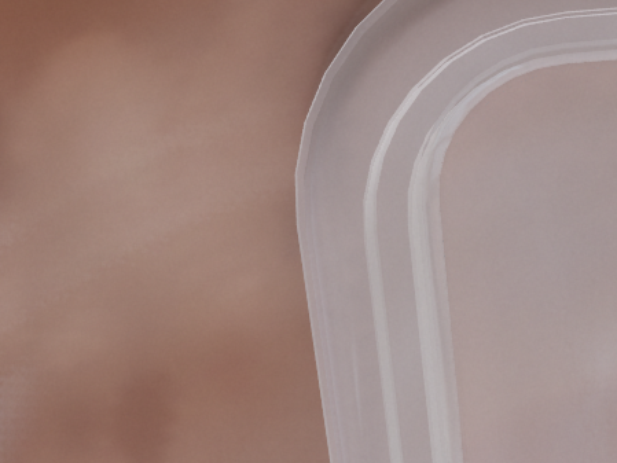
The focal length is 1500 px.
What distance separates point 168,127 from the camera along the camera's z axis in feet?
0.59

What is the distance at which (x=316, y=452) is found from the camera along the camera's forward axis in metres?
0.20

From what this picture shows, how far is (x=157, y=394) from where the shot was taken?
195 mm

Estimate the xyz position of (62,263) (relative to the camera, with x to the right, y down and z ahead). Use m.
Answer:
(-0.030, 0.004, 0.188)

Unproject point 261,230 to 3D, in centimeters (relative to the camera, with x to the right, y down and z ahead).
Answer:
(-0.6, 0.0, 18.4)

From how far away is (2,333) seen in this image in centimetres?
19.3

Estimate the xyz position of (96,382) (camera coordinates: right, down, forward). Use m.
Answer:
(-0.027, 0.019, 0.195)

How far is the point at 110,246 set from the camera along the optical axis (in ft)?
0.61

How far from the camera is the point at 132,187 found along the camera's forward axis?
0.601ft

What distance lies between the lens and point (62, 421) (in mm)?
197

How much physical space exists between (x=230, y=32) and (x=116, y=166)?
2.2 cm

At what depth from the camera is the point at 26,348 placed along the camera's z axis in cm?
19.3

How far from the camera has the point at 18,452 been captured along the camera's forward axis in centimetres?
20.0
